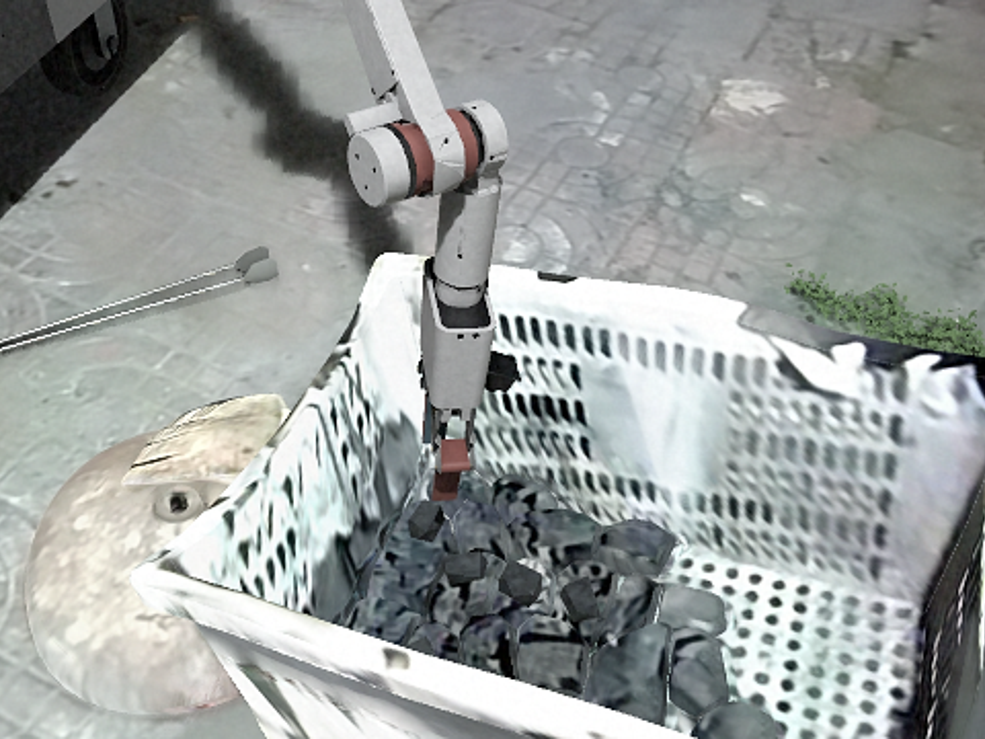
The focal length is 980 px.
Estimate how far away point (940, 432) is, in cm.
69.8
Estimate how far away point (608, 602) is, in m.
0.846
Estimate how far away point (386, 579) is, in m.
0.871
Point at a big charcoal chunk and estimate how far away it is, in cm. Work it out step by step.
Location: (548, 643)
Edge pixels: (546, 685), (557, 620)
Size in the image = √((557 − 546)² + (685 − 620)²) = 66 px
True size ≈ 5.4 cm
Distance = focal length × true size ÷ size in the image = 980 × 5.4 ÷ 66 = 80.2 cm
